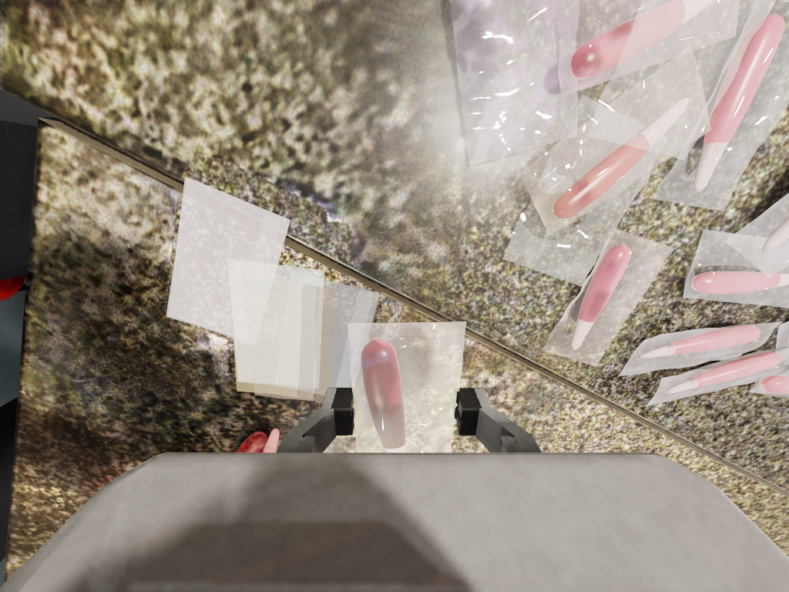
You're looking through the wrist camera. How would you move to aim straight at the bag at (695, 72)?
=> Right: 17.3 cm / up: 17.3 cm.
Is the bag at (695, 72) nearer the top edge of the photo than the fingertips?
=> Yes.
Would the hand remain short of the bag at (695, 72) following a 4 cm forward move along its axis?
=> Yes.
